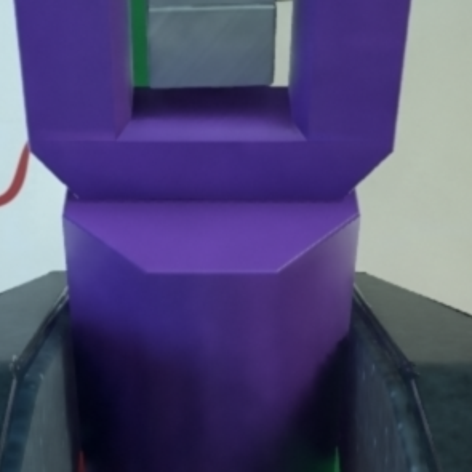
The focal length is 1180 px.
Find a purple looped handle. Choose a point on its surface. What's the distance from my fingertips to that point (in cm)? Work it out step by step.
Where the fingertips would meet: pixel (207, 294), depth ≈ 10.2 cm
Purple looped handle: pixel (175, 370), depth ≈ 7.9 cm
Forward = object depth - fingertip depth = 7.9 - 10.2 = -2.3 cm
Right of the fingertips ≈ -0.2 cm
Down from the fingertips ≈ 0.2 cm
Distance = √(forward² + right² + down²) = √((-2.3)² + (-0.2)² + 0.2²) = 2.3 cm
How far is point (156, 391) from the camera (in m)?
0.080
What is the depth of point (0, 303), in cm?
8.7
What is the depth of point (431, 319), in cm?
8.2
